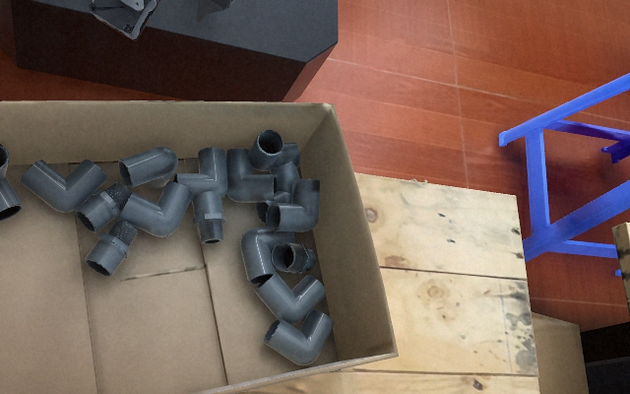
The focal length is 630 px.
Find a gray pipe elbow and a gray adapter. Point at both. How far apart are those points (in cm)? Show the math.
Gray pipe elbow: pixel (178, 195), depth ≈ 53.9 cm
Gray adapter: pixel (280, 260), depth ≈ 56.1 cm
Gap across the image ≈ 10.3 cm
Depth gap = 56.1 - 53.9 = 2.2 cm
Distance = √(gap across the image² + depth gap²) = √(10.3² + 2.2²) = 10.5 cm
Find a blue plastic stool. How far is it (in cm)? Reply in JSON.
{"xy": [557, 231], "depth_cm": 130.9}
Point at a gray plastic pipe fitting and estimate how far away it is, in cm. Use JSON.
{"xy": [45, 187], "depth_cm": 50.5}
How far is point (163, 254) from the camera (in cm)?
54.8
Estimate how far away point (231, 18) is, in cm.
109.3
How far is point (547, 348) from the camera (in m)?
0.92
